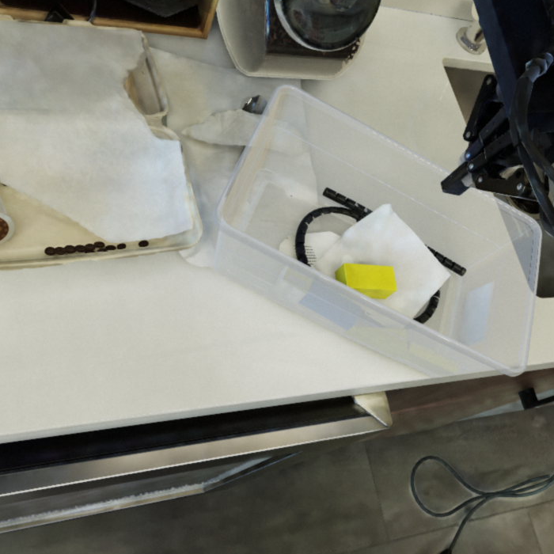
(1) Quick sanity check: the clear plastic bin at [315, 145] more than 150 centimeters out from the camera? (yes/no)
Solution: No.
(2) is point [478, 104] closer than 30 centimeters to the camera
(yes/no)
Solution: No.
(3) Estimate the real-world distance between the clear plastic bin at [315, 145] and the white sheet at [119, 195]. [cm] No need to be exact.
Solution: As the crow flies, the clear plastic bin at [315, 145] to the white sheet at [119, 195] is 22 centimeters.
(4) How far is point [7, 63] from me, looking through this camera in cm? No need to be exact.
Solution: Along the camera's viewing axis, point [7, 63] is 58 centimeters out.
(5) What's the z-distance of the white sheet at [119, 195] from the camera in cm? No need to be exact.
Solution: Relative to the camera, the white sheet at [119, 195] sits at a depth of 57 centimeters.
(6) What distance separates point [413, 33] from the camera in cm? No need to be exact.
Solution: In this image, the depth of point [413, 33] is roughly 90 centimeters.
